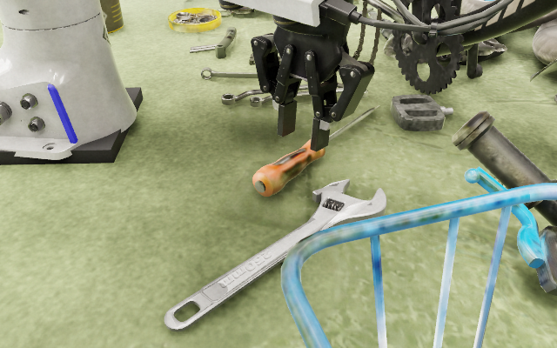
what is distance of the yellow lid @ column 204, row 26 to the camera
97.1 centimetres

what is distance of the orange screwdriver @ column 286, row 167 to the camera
54.9 centimetres

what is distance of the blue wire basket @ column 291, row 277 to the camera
23.7 centimetres

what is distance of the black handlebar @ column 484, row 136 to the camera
45.1 centimetres

